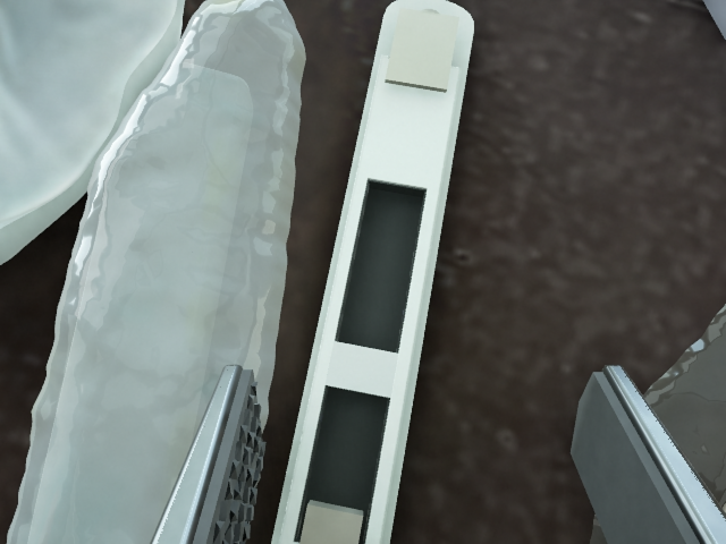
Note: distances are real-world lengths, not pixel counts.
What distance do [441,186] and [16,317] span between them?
0.389ft

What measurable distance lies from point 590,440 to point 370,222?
7.0 centimetres

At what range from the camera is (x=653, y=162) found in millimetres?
154

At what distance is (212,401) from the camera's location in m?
0.10

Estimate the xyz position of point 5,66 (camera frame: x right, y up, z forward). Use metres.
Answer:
(-0.072, 0.041, 0.109)

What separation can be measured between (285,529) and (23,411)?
0.08 m

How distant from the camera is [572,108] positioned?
0.16 m

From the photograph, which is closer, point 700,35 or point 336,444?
point 336,444

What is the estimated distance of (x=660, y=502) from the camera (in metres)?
0.09

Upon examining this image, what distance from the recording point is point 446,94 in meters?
0.14

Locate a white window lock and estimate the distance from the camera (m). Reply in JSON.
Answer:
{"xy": [371, 365], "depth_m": 0.123}

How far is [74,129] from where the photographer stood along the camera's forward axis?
126 millimetres

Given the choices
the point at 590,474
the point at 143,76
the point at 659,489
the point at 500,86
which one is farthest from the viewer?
the point at 500,86

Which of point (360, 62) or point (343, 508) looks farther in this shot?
point (360, 62)

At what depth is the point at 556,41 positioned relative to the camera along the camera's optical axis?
0.16m

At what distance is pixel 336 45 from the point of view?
0.16 meters

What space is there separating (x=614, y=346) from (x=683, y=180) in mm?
52

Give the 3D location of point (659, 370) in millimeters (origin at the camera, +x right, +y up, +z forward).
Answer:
(76, -25, 140)
